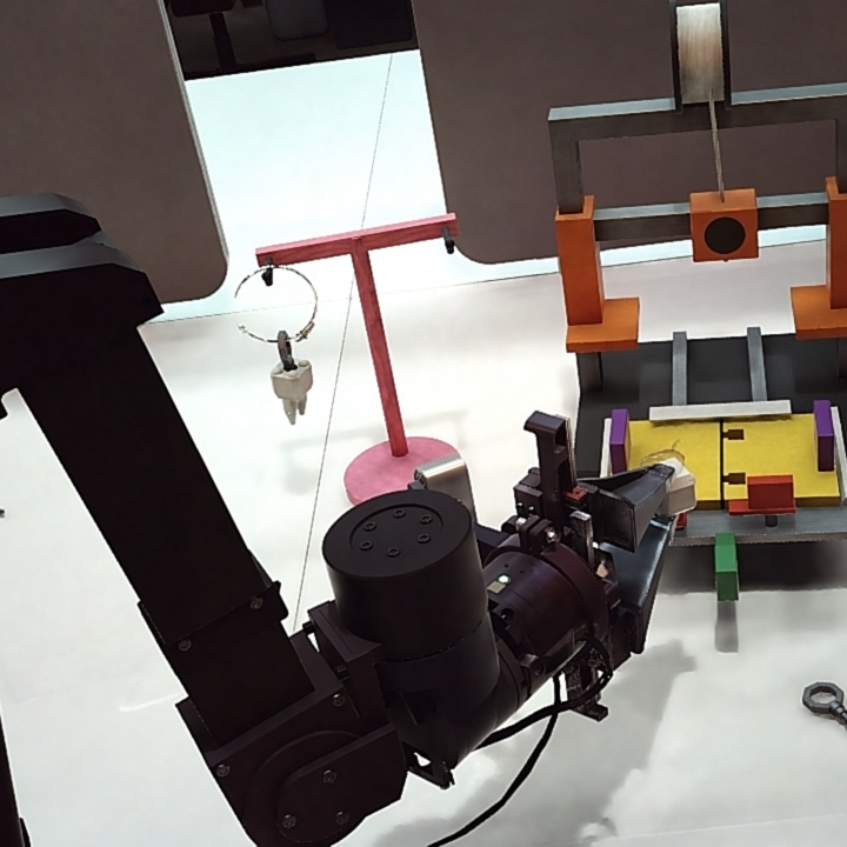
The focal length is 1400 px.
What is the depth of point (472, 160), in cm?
116.9
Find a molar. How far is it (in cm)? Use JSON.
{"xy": [291, 381], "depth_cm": 91.4}
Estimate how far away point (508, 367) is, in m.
1.11
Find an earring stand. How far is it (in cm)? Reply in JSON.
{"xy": [373, 472], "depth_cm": 98.4}
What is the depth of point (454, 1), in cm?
109.7
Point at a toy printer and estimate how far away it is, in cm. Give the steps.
Position in the image: (822, 328)
Opposite edges: (701, 4), (728, 600)
Span in the image = sqrt((728 - 701)**2 + (600 - 4)**2) = 597 px
True span ~ 35.5 cm
Distance = focal length * true span / span in the image = 1400 * 35.5 / 597 = 83.2 cm
